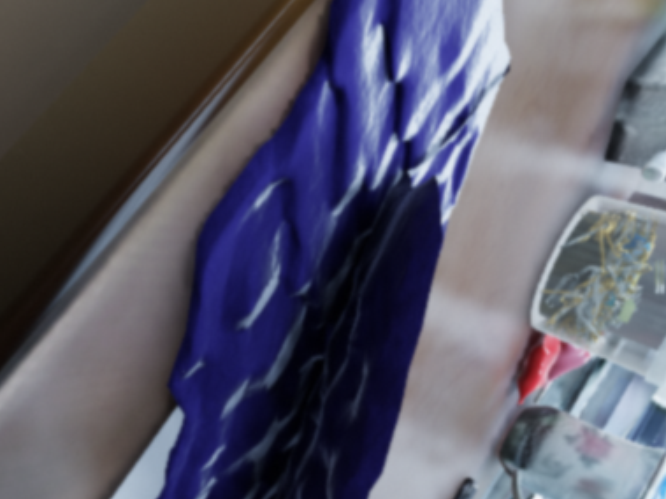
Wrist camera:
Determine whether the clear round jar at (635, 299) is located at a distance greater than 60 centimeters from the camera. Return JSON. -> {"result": false}
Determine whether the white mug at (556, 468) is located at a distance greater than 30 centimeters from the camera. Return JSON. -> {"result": true}
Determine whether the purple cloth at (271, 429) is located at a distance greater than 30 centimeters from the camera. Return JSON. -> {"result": false}
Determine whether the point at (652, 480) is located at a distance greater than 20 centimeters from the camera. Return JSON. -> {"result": true}
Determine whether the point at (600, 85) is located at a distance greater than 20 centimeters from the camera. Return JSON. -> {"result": true}
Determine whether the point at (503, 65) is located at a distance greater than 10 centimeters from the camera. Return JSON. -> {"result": true}
